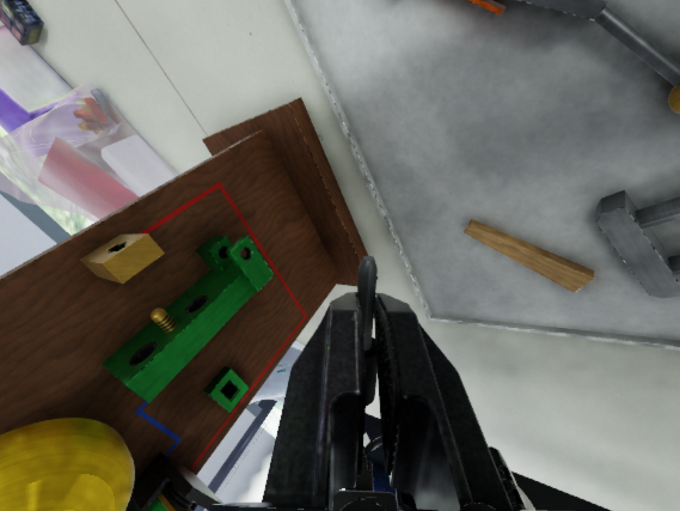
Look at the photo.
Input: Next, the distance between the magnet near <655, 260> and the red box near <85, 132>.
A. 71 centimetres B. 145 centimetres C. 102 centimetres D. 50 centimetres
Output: D
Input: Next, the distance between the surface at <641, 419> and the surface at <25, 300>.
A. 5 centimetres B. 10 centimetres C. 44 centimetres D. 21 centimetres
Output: C
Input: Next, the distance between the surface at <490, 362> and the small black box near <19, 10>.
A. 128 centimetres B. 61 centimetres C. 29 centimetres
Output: B
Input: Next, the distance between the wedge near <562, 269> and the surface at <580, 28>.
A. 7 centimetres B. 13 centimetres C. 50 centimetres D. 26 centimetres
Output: B
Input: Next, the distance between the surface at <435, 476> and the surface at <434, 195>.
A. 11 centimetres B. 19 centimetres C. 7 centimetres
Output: B
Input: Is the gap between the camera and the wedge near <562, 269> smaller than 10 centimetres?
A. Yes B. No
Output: B
